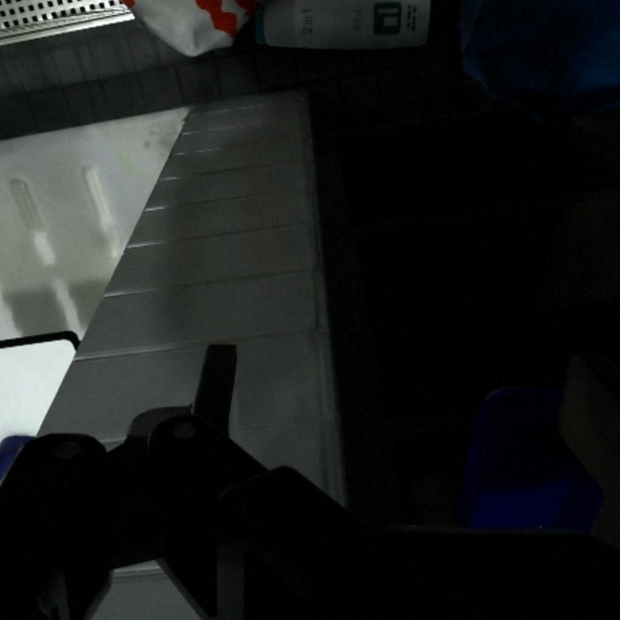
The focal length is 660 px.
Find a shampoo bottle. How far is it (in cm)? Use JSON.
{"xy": [296, 21], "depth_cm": 78.5}
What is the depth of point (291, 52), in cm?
84.2
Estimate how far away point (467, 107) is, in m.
0.872
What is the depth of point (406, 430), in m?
0.352
